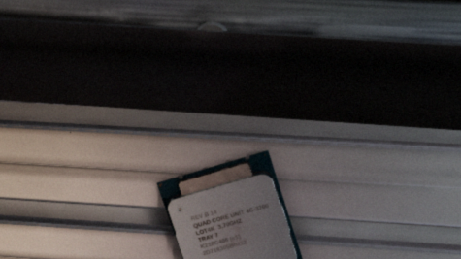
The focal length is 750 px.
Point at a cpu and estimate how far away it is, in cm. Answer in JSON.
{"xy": [261, 250], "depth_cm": 28.8}
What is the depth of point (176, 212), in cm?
28.8
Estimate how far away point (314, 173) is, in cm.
28.5
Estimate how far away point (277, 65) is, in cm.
10.5
